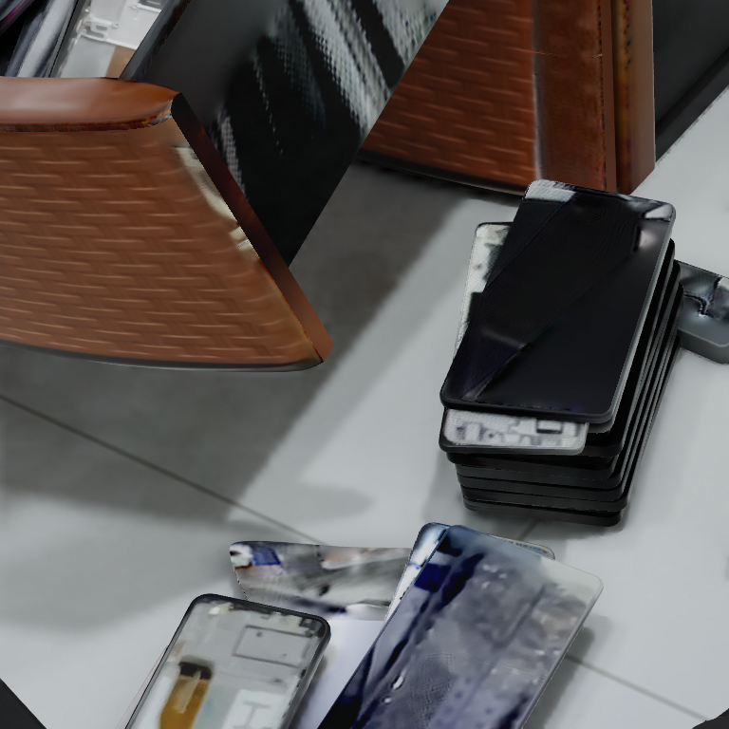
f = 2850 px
Compute the depth of the wrapped screen at pixel <447, 636> in camera coordinates. Tell me briefly.
143 cm or so.
does the camera sit more than 100 cm from pixel <476, 76>
(Y/N)
Y
How far back from the lens is pixel <112, 87>? Tell me briefly.
Its depth is about 128 cm.
Quick one: depth of pixel <59, 280>? Tell me briefly.
It's 141 cm away.
How far is pixel <581, 70> from where the picture was taken? Tell me briefly.
About 165 cm.
How far into the scene is pixel <209, 57>, counting from the camera? Tell me briefly.
Depth: 134 cm.
Quick one: depth of pixel <202, 623>? Tell me briefly.
Close to 145 cm.
What distance separates pixel <209, 57> from the wrapped screen at pixel <447, 636>? Tell me briefly.
Around 31 cm, point to point.
